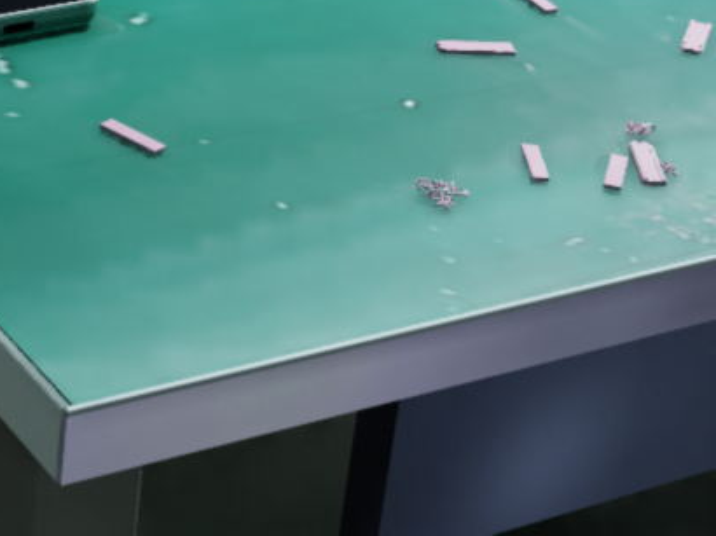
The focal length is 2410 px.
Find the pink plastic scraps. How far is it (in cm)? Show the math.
Location: (510, 49)
Endpoints: (435, 46), (515, 49)
Size in pixels = √((515 - 435)² + (49 - 46)²) = 80 px
Real size ≈ 3.2 cm
Distance from the camera = focal length · real size / size in pixels = 2410 · 3.2 / 80 = 96.4 cm
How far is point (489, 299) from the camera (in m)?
0.782
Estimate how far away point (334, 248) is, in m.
0.801
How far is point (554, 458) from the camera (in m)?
0.833
